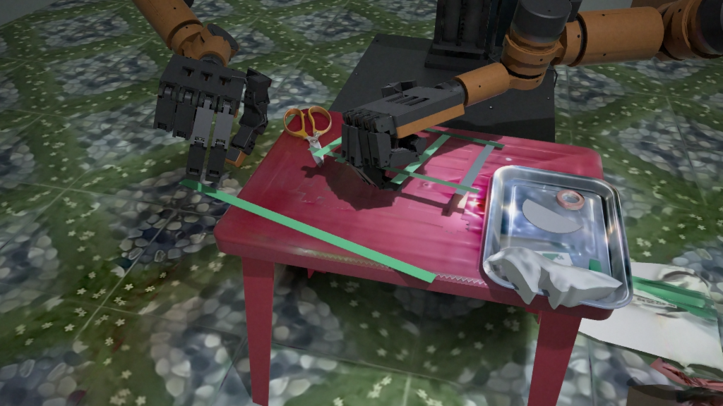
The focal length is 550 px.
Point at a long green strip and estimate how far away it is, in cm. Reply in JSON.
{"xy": [385, 260], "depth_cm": 82.5}
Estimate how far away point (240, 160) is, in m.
0.963
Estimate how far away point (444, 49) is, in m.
1.528
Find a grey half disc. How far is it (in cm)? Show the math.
Pixel: (557, 223)
Edges: (522, 208), (571, 232)
Span in the image = √((571 - 522)² + (232 - 208)²) = 55 px
Physical span ≈ 8.7 cm
Depth = focal length · physical span / span in the image = 550 · 8.7 / 55 = 87.0 cm
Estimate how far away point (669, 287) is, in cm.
137.7
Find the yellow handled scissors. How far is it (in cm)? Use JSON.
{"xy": [314, 141], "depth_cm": 106.4}
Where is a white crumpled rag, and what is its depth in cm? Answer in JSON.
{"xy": [570, 280], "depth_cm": 73.2}
